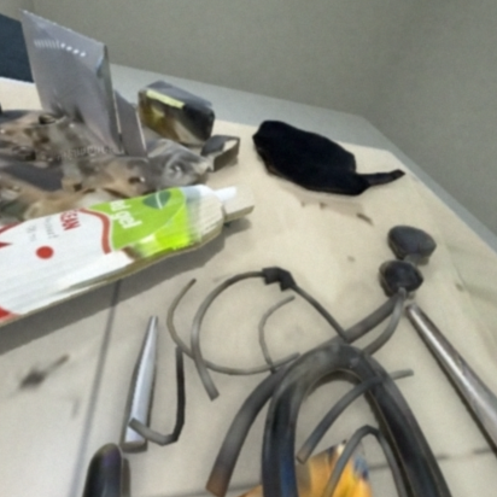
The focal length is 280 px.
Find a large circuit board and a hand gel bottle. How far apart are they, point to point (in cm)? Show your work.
Large circuit board: at (101, 130), depth ≈ 25.0 cm
Hand gel bottle: at (11, 282), depth ≈ 12.6 cm
Offset in the image plane ≈ 11.1 cm
Depth offset = 25.0 − 12.6 = 12.4 cm
Distance = √(offset in the image plane² + depth offset²) = √(11.1² + 12.4²) = 16.6 cm
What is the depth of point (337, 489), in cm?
12.1
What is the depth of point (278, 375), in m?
0.145
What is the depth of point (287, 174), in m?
0.322
